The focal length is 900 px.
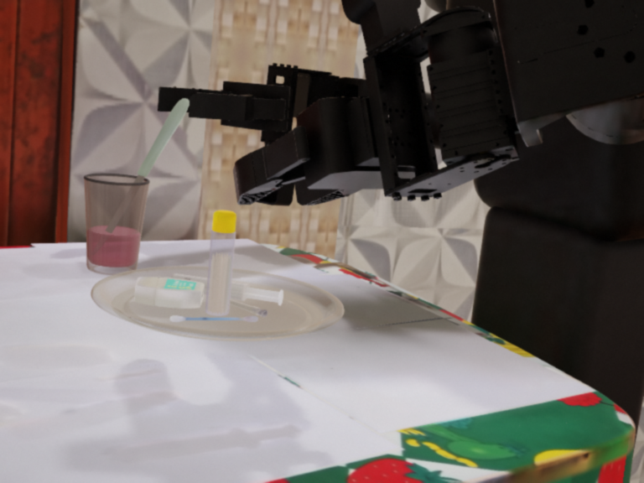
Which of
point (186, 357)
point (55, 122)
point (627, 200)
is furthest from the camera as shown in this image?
point (55, 122)

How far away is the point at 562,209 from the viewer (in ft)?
3.036

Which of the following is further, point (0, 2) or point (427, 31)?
point (0, 2)

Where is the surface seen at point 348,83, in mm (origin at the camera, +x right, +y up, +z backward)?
(34, 202, -1154)

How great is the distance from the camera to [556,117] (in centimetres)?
47.8

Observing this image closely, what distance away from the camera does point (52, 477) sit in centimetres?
50.7

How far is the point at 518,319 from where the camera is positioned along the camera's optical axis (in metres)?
0.989

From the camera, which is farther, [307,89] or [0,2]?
[307,89]

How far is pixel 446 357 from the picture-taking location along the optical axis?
79.6 cm

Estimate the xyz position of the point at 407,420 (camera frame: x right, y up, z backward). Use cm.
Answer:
(6.1, -12.7, -64.2)

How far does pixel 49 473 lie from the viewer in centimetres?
51.1

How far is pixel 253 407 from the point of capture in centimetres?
63.8

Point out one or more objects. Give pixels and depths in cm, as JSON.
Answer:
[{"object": "syringe", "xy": [245, 290], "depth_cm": 87.9}, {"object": "clear cup", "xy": [114, 243], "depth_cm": 94.6}, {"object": "small cylindrical container", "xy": [218, 244], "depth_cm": 80.8}]

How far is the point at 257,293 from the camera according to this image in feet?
2.888

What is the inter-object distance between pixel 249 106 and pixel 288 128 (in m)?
0.111

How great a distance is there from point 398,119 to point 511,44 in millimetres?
145

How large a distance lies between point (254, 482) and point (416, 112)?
10.55 inches

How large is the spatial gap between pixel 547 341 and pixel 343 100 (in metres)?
0.449
